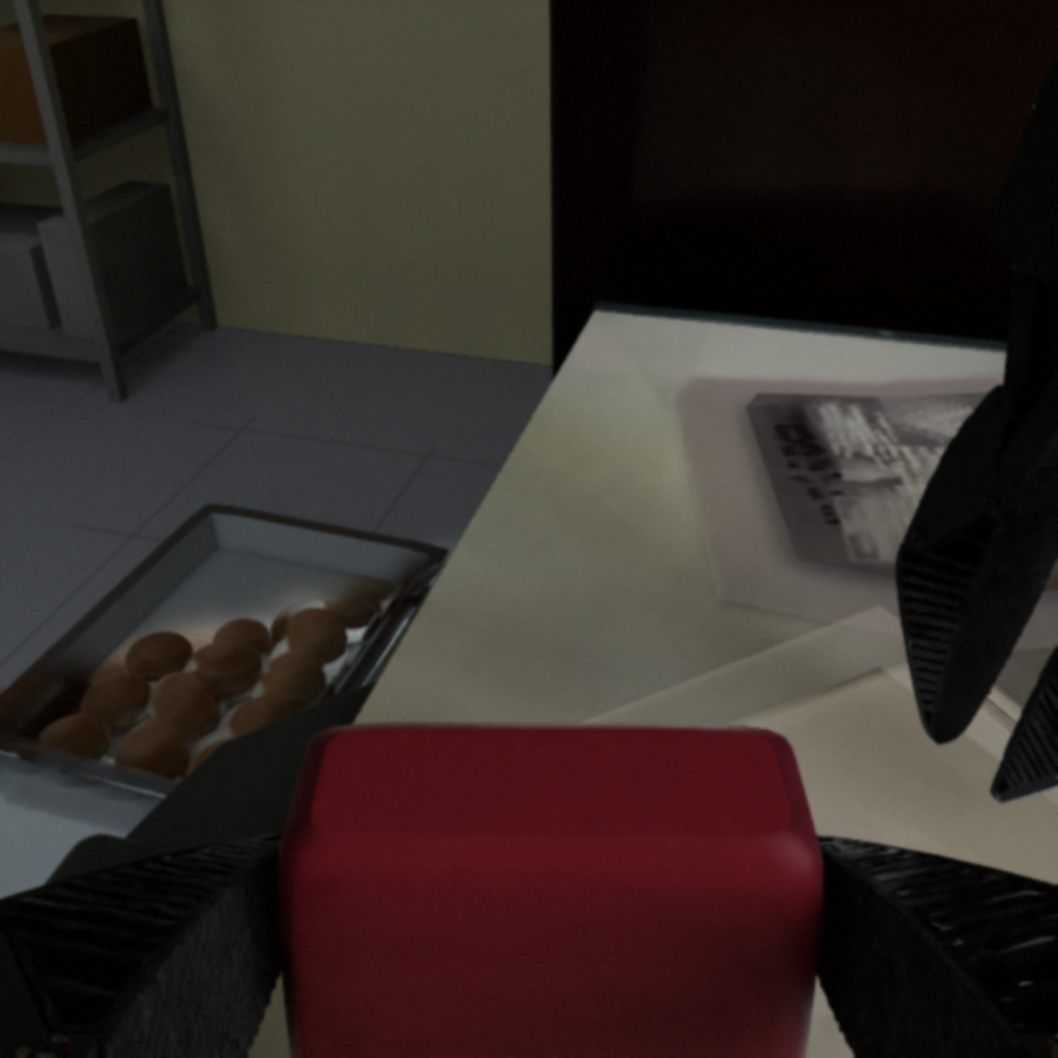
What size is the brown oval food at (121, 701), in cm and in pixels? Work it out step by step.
True size ≈ 8.6 cm
Edges: (82, 701), (145, 701)
Size in the image = 145 − 82 = 63 px
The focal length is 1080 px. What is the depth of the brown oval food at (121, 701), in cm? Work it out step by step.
Depth = focal length × true size / size in the image = 1080 × 8.6 / 63 = 147.4 cm
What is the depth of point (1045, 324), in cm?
25.8
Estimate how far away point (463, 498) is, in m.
2.058
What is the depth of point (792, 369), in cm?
51.4
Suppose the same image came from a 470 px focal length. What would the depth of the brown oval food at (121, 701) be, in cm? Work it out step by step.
Depth = focal length × true size / size in the image = 470 × 8.6 / 63 = 64.2 cm
